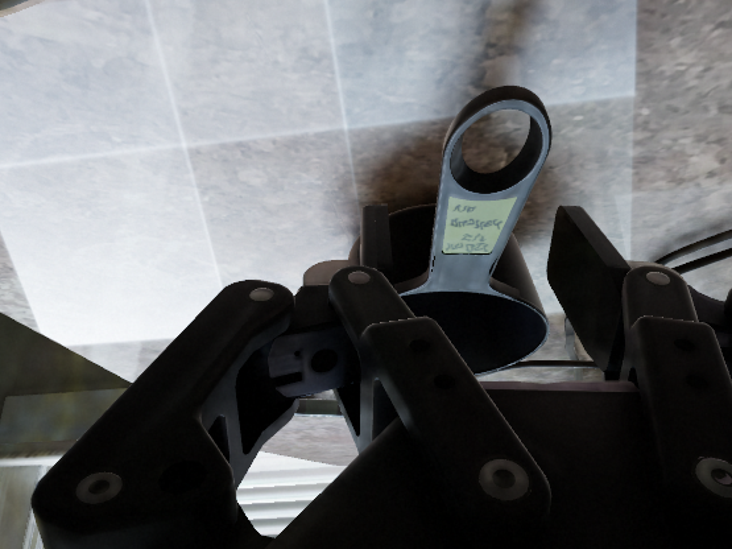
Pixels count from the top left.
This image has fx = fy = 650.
Prompt: Tell me how far into the scene the black measuring cup located at [451, 256] sits, measured from the camera. No need to be exact. Spell it out.
Response: seven inches

Prompt: Tell me how far into the scene the point at [128, 528] sits, measured from the camera. No need to be exact. Spell it out.
Response: three inches

Prompt: Tell me how far into the scene the point at [40, 74] sits, measured from the camera. No need to be exact. Spell it out.
Response: seven inches

